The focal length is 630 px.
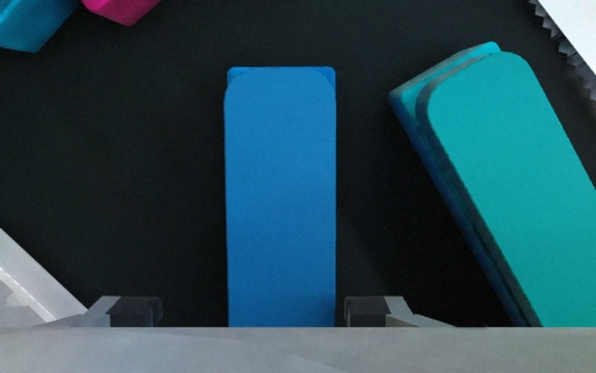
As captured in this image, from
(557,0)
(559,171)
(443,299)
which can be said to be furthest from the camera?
(443,299)

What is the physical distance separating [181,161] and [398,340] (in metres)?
0.138

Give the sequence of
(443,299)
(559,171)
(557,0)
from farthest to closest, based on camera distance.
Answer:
(443,299) > (557,0) > (559,171)

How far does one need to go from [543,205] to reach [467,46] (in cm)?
7.4

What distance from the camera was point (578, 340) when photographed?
0.335 ft

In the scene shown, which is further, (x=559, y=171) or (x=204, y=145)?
(x=204, y=145)

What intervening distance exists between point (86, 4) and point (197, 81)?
0.050 meters

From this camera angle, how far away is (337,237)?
22.6cm

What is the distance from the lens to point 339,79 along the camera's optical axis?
0.218 meters

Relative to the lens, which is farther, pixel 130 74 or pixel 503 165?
pixel 130 74

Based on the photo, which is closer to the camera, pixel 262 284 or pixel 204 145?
pixel 262 284

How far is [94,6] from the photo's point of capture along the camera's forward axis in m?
0.179

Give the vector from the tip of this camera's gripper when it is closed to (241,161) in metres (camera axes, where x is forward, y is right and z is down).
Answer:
(0.000, -0.003, -0.042)

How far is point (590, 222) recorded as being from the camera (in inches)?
6.49

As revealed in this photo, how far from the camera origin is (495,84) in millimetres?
161

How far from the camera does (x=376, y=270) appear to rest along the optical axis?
0.227 m

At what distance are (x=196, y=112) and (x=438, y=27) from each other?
8.8 cm

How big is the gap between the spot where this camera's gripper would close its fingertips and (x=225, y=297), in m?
0.067

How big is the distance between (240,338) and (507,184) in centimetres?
9.2

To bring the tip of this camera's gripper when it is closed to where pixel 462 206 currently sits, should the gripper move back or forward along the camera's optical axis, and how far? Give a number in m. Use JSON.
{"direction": "forward", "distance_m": 0.022}

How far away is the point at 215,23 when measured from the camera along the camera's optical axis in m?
0.216

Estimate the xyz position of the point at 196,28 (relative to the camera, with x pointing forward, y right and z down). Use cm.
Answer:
(21.7, -3.5, -5.4)

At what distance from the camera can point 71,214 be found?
0.226 m

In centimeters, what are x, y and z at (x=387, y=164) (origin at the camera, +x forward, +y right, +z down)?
(22.2, 3.2, -0.8)

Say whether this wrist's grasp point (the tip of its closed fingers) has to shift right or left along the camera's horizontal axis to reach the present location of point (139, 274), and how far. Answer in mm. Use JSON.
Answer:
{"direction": "left", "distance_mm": 46}

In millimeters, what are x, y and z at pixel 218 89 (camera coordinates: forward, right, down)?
(219, -28, -34)

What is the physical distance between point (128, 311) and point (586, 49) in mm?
168
